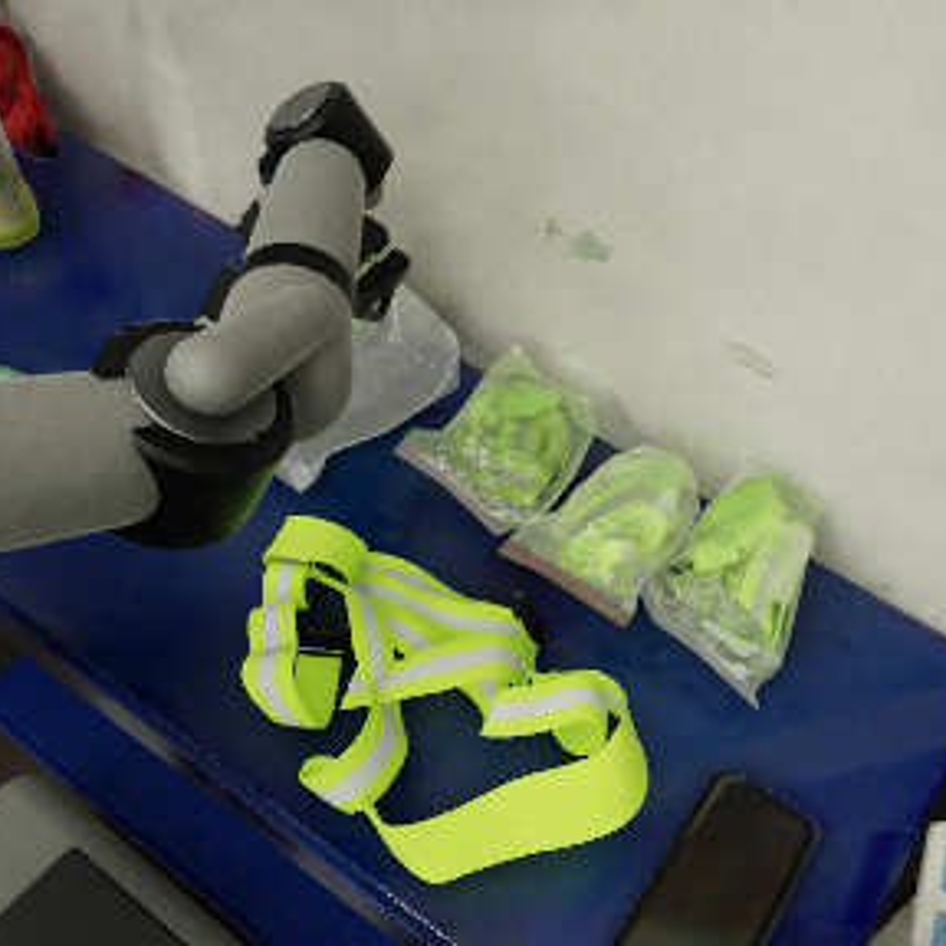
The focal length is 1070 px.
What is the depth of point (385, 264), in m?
0.864
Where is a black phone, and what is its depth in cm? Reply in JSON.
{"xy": [727, 832], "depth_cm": 69.6}
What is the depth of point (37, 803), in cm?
122.4
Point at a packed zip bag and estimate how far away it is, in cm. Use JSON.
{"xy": [648, 520], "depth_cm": 78.4}
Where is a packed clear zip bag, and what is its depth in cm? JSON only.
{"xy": [497, 431], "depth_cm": 83.0}
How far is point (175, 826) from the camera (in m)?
1.326
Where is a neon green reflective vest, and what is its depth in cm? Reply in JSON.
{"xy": [569, 704], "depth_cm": 68.2}
